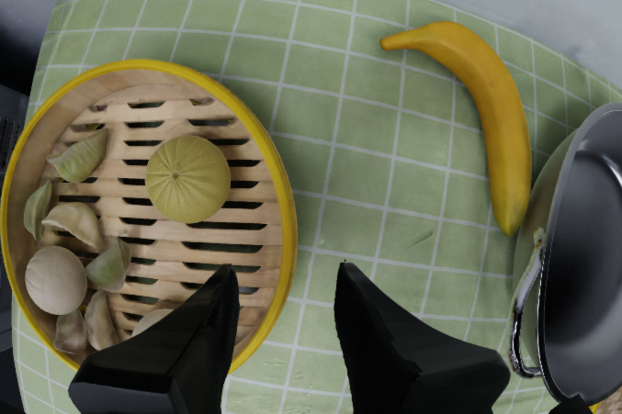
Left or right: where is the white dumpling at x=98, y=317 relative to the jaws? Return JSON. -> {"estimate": "left"}
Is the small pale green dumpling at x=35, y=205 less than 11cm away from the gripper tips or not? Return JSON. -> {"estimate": false}
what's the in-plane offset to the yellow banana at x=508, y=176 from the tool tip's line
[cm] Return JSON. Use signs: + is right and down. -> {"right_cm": 16.3, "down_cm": -1.3}
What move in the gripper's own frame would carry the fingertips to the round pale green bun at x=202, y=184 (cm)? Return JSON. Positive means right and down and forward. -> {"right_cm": -4.7, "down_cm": -1.7, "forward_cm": 6.5}
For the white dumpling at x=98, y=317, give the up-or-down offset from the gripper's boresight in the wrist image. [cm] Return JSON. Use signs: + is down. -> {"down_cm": 7.5}
